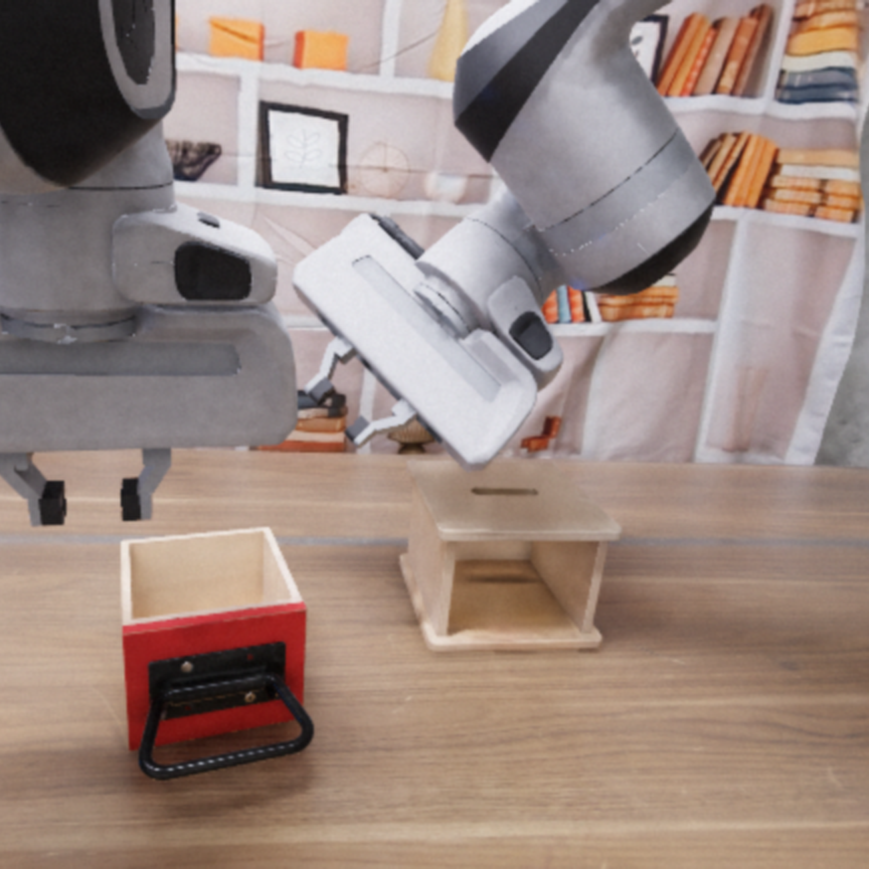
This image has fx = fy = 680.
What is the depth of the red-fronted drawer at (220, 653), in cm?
43.0
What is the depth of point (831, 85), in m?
0.916
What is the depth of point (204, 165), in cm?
84.2
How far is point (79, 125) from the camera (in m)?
0.170
